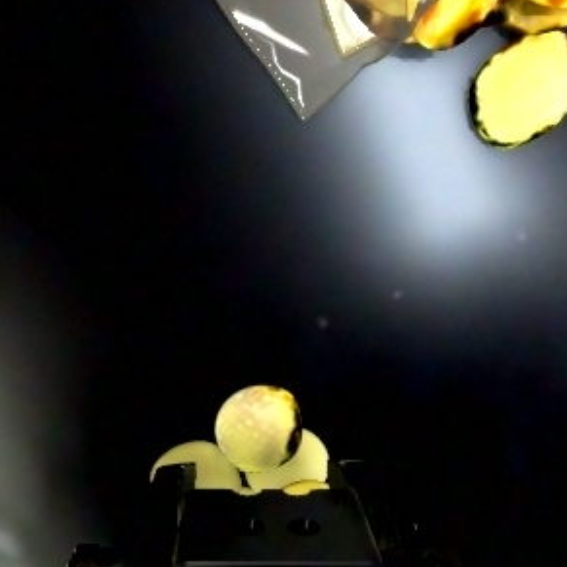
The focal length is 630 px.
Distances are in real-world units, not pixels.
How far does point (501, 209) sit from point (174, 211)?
0.374ft

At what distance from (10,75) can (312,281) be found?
0.393 ft

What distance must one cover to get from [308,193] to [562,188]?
88mm

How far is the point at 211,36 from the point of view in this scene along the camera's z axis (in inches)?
8.36

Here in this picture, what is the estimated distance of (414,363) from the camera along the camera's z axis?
23.9cm

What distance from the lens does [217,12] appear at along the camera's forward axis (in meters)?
0.212

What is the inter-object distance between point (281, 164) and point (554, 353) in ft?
0.407

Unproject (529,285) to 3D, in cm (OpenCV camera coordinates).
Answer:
(8.8, 0.2, 23.9)

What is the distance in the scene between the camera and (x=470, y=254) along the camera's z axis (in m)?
0.234

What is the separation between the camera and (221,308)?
0.228m

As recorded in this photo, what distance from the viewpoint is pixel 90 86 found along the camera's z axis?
0.211 m

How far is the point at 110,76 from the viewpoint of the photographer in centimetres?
21.1

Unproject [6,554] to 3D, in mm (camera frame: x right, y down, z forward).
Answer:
(-111, 108, 236)

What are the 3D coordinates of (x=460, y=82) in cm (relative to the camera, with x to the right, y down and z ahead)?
(5.7, -6.4, 22.4)

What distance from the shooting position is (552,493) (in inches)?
10.07

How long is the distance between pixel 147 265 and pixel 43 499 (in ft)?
0.333

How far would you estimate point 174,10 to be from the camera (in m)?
0.210
